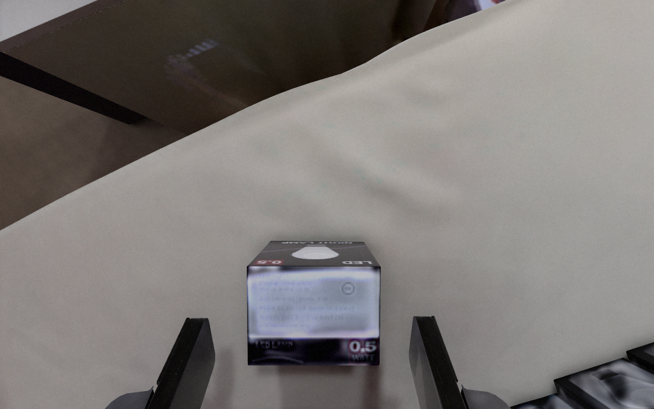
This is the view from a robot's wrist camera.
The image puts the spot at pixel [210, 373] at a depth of 12.4 cm.
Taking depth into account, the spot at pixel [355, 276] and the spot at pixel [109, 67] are 60.2 cm apart.
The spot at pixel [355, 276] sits 13.3 cm from the camera.
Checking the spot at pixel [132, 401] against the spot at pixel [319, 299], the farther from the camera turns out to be the spot at pixel [319, 299].
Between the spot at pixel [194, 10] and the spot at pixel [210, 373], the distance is 52.5 cm.
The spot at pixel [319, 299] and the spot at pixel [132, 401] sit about 6.4 cm from each other.
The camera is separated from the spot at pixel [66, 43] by 47.4 cm.
